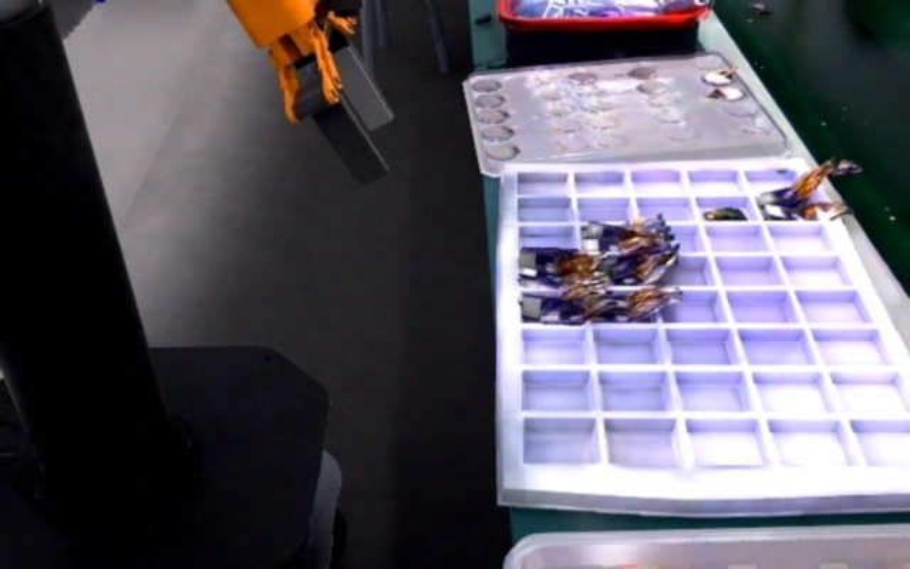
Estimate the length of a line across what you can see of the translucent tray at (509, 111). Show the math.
Actual size ≈ 34.6 cm
Opposite edges: (470, 121), (760, 102)
Size in the image = √((760 - 470)² + (121 - 102)²) = 291 px
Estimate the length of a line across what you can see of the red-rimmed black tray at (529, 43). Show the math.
Actual size ≈ 25.1 cm
Opposite edges: (505, 34), (698, 34)
Size in the image = 698 - 505 = 193 px
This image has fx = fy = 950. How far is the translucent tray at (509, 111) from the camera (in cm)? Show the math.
Depth = focal length × actual size / size in the image = 950 × 34.6 / 291 = 113.0 cm
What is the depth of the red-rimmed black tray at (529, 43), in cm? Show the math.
Depth = focal length × actual size / size in the image = 950 × 25.1 / 193 = 123.5 cm
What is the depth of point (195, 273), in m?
2.24
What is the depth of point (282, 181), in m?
2.60
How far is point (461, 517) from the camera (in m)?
1.62
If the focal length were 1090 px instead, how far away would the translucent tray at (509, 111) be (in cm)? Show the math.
Depth = focal length × actual size / size in the image = 1090 × 34.6 / 291 = 129.6 cm
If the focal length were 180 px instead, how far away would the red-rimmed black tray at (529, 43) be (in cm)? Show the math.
Depth = focal length × actual size / size in the image = 180 × 25.1 / 193 = 23.4 cm
